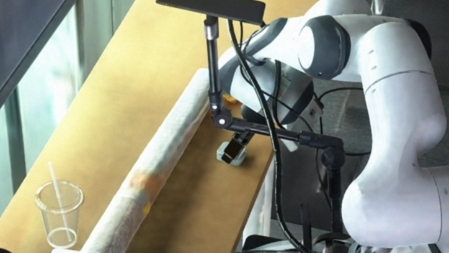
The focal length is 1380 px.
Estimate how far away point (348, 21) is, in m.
2.19
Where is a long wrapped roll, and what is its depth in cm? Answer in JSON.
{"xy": [123, 207], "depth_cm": 262.5}
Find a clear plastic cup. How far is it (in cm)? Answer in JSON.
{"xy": [64, 235], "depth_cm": 263.3}
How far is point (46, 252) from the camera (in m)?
2.65
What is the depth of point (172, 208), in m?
2.75
